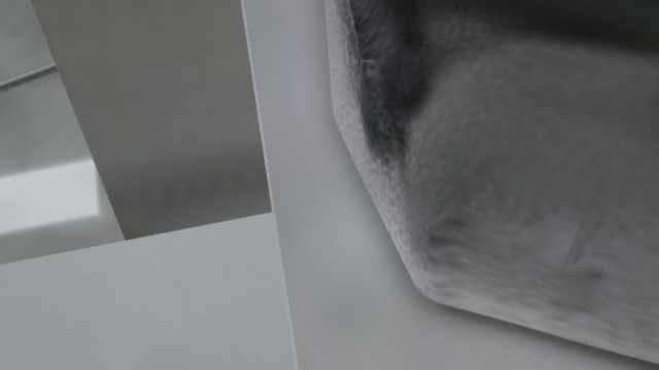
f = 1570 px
Taking the surface at (x=353, y=201) as the closer one, how much farther is the surface at (x=15, y=207)?
A. 3548 mm
B. 1709 mm
C. 824 mm
B

Estimate the camera's range to the surface at (x=593, y=267).
A. 781 mm
B. 317 mm
C. 498 mm
B

delta depth the surface at (x=25, y=199) vs the surface at (x=613, y=266)?
A. 902 mm
B. 3447 mm
C. 6740 mm
D. 1763 mm
D

Say the depth of the surface at (x=529, y=73).
A. 1469 mm
B. 156 mm
C. 696 mm
D. 329 mm
D

Give me the range from the camera to the surface at (x=418, y=162).
A. 161 mm
B. 335 mm
C. 77 mm
B

